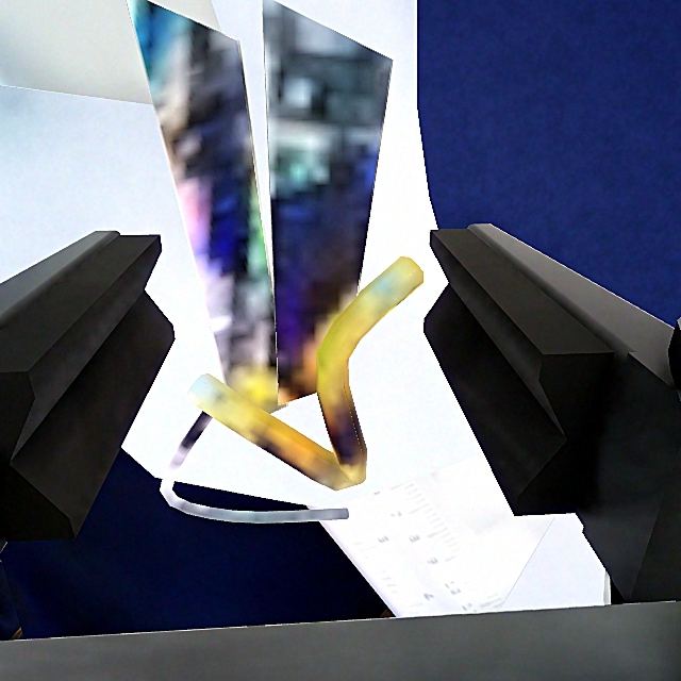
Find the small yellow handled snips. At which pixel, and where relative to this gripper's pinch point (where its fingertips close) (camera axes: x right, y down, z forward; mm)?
(205,138), offset (-17, -26, -7)

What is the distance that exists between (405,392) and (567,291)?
0.09 meters

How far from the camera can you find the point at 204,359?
0.15 metres

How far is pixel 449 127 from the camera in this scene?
0.410 ft

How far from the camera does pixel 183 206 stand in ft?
0.34

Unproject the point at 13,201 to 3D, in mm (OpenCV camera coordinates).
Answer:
(-91, -39, 150)

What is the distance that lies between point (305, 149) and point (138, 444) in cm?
10.8

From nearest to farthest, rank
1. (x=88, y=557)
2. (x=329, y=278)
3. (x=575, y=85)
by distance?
(x=329, y=278)
(x=575, y=85)
(x=88, y=557)

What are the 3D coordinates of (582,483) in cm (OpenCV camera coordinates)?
(2.8, 1.7, 6.2)

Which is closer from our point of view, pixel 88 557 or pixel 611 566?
pixel 611 566

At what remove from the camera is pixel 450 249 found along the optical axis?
0.295 ft

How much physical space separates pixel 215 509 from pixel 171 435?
0.05m

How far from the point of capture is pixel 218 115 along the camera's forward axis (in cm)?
10.1

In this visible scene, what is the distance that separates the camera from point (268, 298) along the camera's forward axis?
0.10m

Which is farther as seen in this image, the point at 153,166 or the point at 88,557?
the point at 88,557

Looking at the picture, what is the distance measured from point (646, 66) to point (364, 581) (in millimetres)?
347

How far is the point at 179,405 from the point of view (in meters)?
0.16

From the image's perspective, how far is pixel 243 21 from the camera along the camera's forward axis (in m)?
0.14
